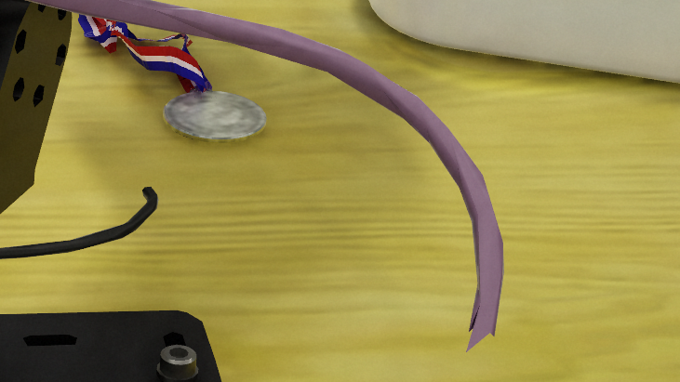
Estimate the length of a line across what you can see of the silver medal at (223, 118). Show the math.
True size ≈ 3.7 cm
Opposite edges: (163, 107), (264, 126)
Apparent size = √((264 - 163)² + (126 - 107)²) = 103 px
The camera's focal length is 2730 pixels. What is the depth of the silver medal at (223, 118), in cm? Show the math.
Distance from the camera = focal length × true size / apparent size = 2730 × 3.7 / 103 = 98.1 cm
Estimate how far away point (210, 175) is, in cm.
93.1
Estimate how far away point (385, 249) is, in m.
0.89
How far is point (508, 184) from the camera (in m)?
0.94
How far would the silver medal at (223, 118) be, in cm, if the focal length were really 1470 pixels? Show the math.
Distance from the camera = focal length × true size / apparent size = 1470 × 3.7 / 103 = 52.8 cm
